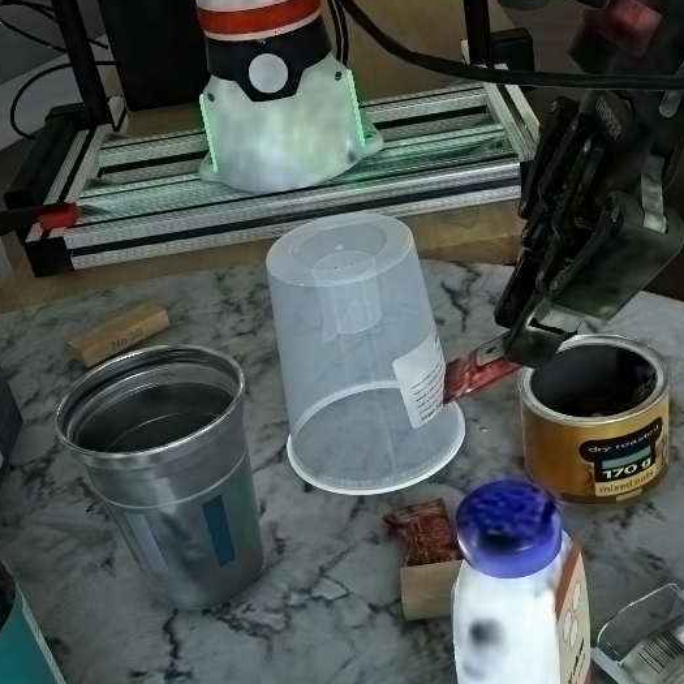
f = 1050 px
Q1. What depth would a depth sensor at the camera report for the translucent plastic container @ (x=344, y=342)? Use a full sentence.
A1. From the viewpoint of this photo, the translucent plastic container @ (x=344, y=342) is 583 mm away.

Q2. camera to the red packet @ (x=486, y=371) distance pls
Answer in a sentence.
A2. The distance from the camera to the red packet @ (x=486, y=371) comes out to 475 mm.

Q3. Find the distance between the grey tapered container @ (x=159, y=474) and the camera. Use a full sentence.
A3. Seen from the camera, the grey tapered container @ (x=159, y=474) lies at a depth of 503 mm.

Q4. camera to the blue capped bottle @ (x=494, y=642) distance pls
Use a full sentence.
A4. The range from the camera to the blue capped bottle @ (x=494, y=642) is 390 mm.

Q5. Is it the case that the surface at (x=418, y=173) lies farther from the camera than the surface at (x=214, y=541)?
A5. yes

Q6. Taking the surface at (x=636, y=285) as the closer one, how much farther is the surface at (x=71, y=47)? Use a full sentence.
A6. Measured from the camera, the surface at (x=71, y=47) sits behind the surface at (x=636, y=285) by 814 mm.

Q7. Taking depth into account, what's the distance between the translucent plastic container @ (x=344, y=342) and the surface at (x=396, y=642)? Use a full sentence.
A7. Measured in 3D, the distance from the translucent plastic container @ (x=344, y=342) to the surface at (x=396, y=642) is 165 mm.

Q8. How far is the blue capped bottle @ (x=494, y=642) from the surface at (x=69, y=623)? Use a full sentence.
A8. The straight-line distance between the blue capped bottle @ (x=494, y=642) and the surface at (x=69, y=623) is 285 mm.

